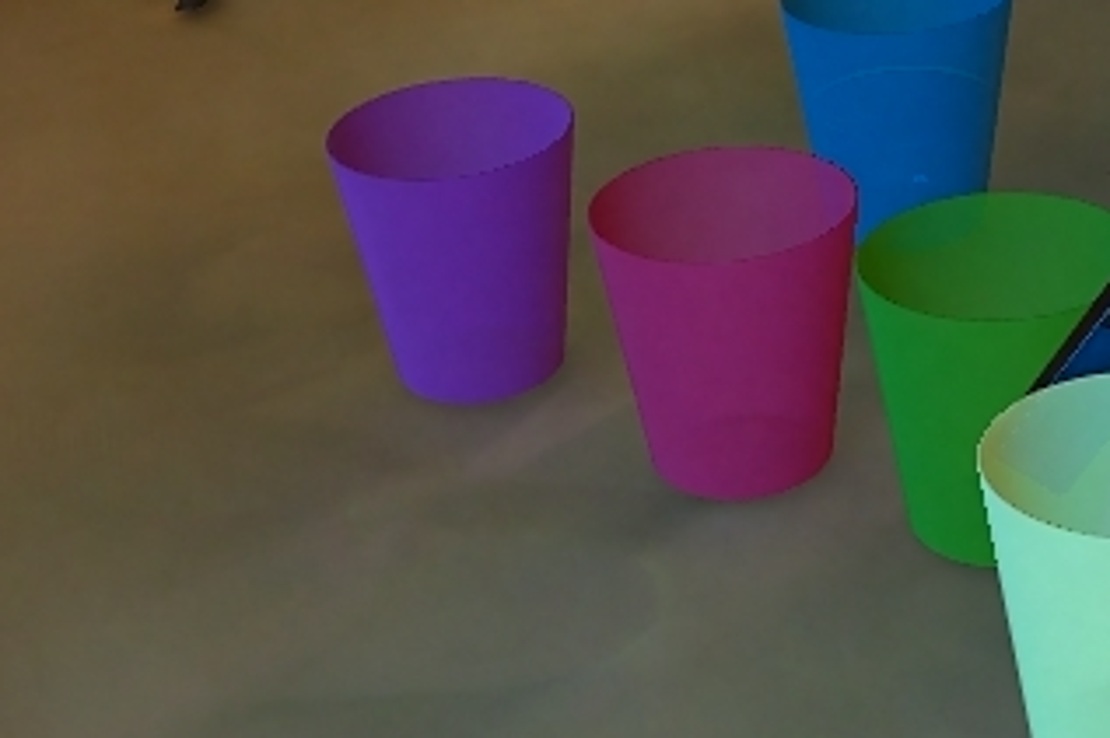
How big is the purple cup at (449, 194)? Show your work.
Physical span ~ 10.4 cm
Endpoints: (449, 80), (449, 401)
Span in the image = 401 - 80 = 321 px
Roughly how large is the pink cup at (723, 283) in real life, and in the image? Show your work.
Physical span ~ 10.4 cm
Endpoints: (723, 147), (723, 499)
Span in the image = 499 - 147 = 352 px
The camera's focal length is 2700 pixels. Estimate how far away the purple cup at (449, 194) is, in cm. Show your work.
Distance from the camera = focal length * physical span / span in the image = 2700 * 10.4 / 321 = 87.5 cm
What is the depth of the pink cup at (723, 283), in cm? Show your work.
Distance from the camera = focal length * physical span / span in the image = 2700 * 10.4 / 352 = 79.8 cm
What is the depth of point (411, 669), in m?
0.72
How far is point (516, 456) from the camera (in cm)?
81.2
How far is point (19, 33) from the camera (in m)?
1.16
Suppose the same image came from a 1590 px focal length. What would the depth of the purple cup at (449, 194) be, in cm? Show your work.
Distance from the camera = focal length * physical span / span in the image = 1590 * 10.4 / 321 = 51.5 cm
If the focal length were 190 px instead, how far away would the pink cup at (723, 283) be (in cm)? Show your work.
Distance from the camera = focal length * physical span / span in the image = 190 * 10.4 / 352 = 5.6 cm
